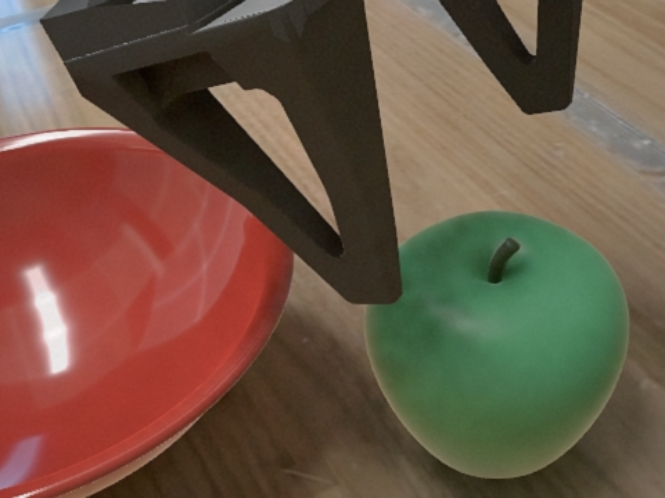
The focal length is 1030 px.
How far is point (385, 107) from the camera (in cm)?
45.1
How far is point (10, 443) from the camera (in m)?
0.30
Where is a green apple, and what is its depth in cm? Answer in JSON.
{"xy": [503, 396], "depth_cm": 24.0}
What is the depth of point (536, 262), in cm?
25.5
